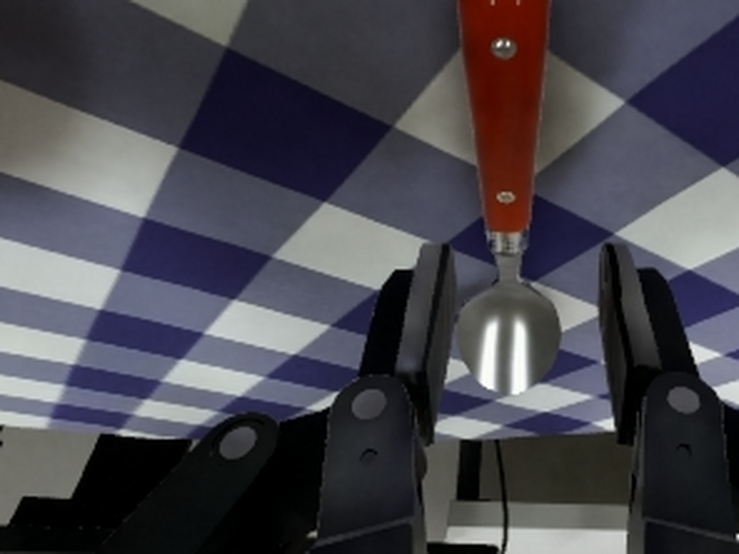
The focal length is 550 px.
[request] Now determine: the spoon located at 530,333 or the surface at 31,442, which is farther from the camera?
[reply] surface at 31,442
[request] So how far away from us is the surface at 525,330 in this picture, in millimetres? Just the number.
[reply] 223
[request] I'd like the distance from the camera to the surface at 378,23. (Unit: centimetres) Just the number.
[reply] 11.1
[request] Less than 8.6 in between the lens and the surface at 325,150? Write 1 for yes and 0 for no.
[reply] 1
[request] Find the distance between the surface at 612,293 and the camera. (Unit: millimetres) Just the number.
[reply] 104
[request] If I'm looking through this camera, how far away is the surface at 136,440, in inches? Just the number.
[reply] 24.1
